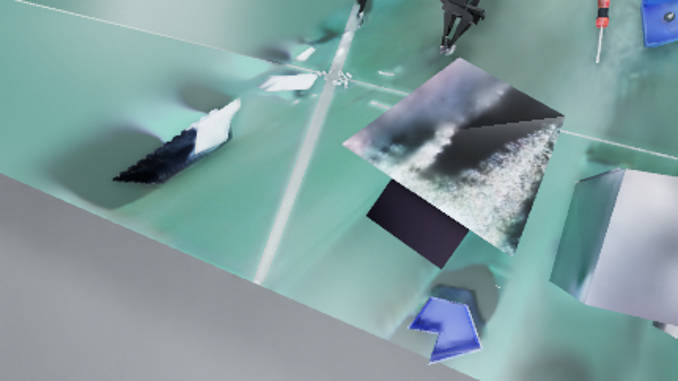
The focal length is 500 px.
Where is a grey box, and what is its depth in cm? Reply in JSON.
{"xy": [606, 238], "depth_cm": 83.8}
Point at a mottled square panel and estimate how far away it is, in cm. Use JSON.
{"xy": [445, 128], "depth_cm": 92.2}
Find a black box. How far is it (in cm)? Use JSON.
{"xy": [408, 222], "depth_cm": 93.2}
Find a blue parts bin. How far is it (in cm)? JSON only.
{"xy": [661, 3], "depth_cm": 116.2}
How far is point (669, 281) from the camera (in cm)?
80.4
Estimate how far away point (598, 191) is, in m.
0.964
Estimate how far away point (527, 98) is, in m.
0.884
